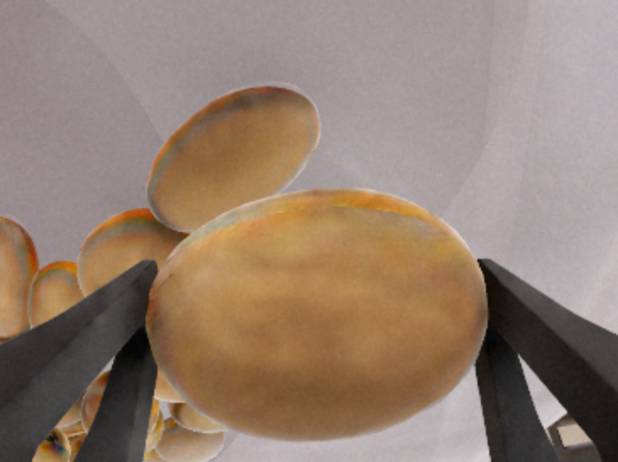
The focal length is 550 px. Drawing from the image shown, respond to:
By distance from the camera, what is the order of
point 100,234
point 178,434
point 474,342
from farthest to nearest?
point 178,434 → point 100,234 → point 474,342

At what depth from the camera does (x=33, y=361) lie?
68mm

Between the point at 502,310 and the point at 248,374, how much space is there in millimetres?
47

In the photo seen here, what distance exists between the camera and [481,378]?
4.29 inches

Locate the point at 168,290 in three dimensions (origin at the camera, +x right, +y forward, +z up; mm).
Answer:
(-25, 97, -11)

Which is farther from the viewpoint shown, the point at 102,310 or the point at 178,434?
the point at 178,434

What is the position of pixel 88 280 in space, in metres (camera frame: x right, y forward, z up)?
(-0.090, 0.215, -0.021)

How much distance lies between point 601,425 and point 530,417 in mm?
38

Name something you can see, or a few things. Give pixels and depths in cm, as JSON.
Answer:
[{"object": "brown potato", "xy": [303, 290], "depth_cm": 8.7}]

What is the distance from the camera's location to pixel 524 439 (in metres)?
0.095

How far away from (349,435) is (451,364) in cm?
2.4

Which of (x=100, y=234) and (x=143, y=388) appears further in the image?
(x=100, y=234)

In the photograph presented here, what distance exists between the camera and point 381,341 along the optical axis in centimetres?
8.8

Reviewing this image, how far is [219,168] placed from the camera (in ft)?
0.627

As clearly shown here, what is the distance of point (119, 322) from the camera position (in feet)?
0.305

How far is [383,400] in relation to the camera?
0.093 m

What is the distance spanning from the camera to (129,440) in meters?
0.097

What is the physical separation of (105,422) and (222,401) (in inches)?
0.98
